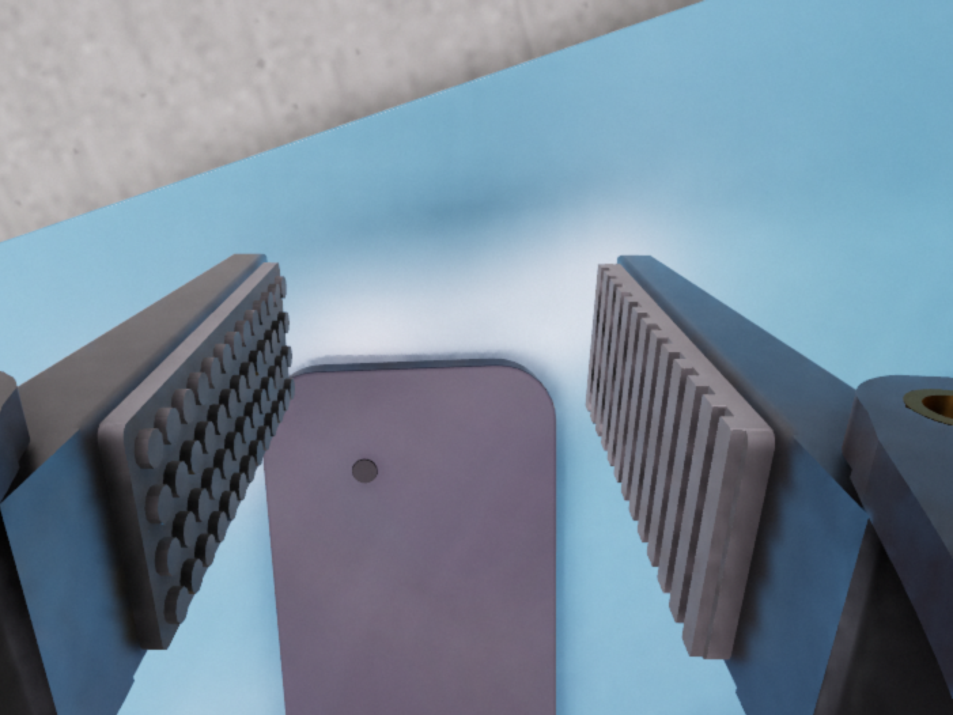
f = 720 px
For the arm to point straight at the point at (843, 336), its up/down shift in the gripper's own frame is 3.4 centimeters down.
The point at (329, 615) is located 13.3 centimeters from the end effector's fingertips.
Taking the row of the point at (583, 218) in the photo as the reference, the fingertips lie below it.
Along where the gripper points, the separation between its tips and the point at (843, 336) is 10.0 centimeters.
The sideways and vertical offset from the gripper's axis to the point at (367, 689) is 2.2 centimeters to the left and 13.4 centimeters down.
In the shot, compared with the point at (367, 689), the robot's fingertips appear higher.
